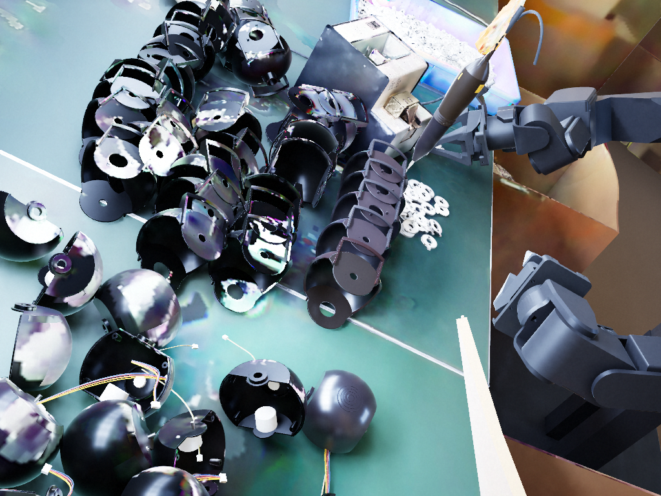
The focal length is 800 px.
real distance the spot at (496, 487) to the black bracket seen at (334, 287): 55.2 centimetres.
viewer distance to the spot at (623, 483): 124.7 centimetres.
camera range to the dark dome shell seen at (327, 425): 85.1 centimetres.
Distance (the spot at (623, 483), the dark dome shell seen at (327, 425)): 63.2 centimetres.
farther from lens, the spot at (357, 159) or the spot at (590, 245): The spot at (590, 245).
